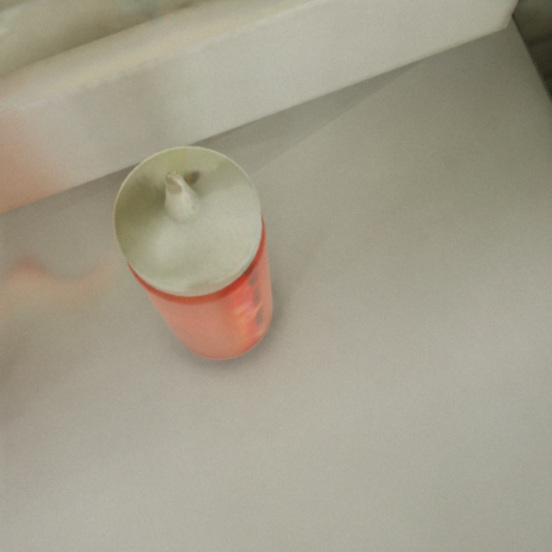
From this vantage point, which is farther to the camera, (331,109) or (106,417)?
(331,109)

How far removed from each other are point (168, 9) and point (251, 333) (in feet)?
0.467

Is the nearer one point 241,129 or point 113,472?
point 113,472

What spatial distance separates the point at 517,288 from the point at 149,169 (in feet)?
0.739

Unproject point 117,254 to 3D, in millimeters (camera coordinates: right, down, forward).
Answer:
(-78, -11, 490)

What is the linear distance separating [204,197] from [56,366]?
19.1 cm

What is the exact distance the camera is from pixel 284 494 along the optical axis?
0.462m

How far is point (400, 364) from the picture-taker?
1.558 ft

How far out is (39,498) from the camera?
0.463m

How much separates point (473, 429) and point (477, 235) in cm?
9.5

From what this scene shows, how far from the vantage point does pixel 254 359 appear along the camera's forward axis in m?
0.477

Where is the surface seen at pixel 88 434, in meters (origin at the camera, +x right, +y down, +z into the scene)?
(-0.089, 0.075, 0.470)

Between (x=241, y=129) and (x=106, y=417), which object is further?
(x=241, y=129)

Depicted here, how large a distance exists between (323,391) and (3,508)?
0.160 m

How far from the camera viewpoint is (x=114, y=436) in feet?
1.540

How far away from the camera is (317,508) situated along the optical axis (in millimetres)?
460

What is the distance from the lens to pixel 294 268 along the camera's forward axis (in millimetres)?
487

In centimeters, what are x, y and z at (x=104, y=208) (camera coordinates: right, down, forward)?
(-8.6, -3.4, 49.6)

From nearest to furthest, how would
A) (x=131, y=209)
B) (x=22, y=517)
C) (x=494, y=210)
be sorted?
(x=131, y=209) < (x=22, y=517) < (x=494, y=210)

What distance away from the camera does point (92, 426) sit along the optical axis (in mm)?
471

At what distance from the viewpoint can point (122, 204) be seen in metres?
0.327

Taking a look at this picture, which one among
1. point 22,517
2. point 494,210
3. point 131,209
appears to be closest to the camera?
point 131,209

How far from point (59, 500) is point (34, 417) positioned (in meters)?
0.041
